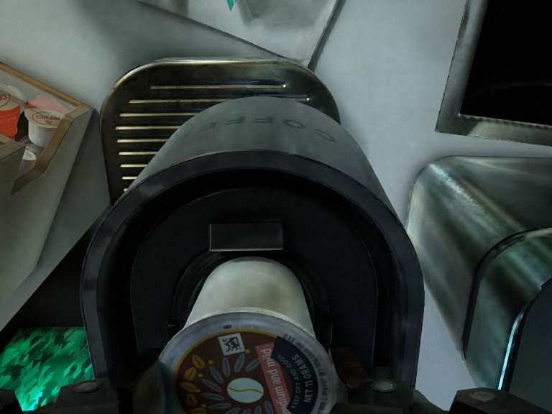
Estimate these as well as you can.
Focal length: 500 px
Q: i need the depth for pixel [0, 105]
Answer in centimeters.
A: Approx. 40.3 cm
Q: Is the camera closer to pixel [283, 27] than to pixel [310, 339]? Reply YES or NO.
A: NO
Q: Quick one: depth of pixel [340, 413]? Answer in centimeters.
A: Approx. 8.0 cm
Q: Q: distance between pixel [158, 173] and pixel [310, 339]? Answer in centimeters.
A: Approx. 6.8 cm
